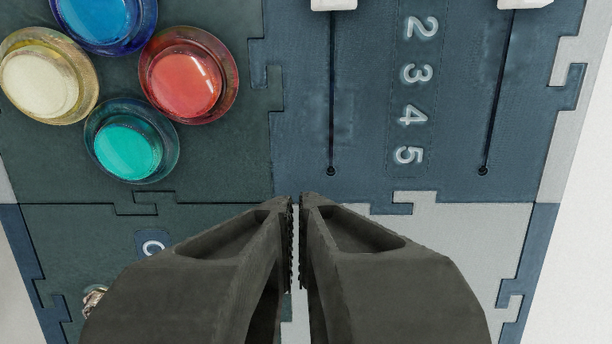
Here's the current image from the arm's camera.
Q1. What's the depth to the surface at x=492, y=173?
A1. 16.8 centimetres

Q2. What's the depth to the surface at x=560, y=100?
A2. 15.5 centimetres

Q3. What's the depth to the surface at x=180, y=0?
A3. 14.2 centimetres

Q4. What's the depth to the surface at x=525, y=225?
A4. 17.9 centimetres

